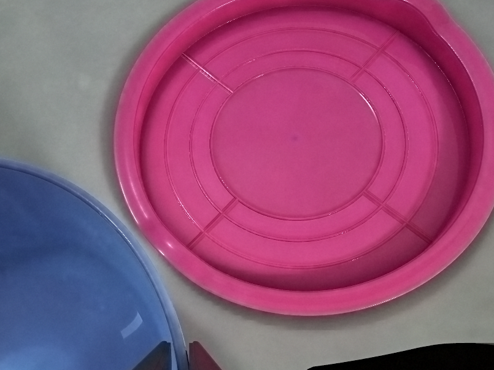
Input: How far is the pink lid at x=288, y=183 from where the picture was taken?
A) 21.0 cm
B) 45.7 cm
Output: A
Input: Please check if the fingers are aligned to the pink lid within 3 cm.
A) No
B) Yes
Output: A
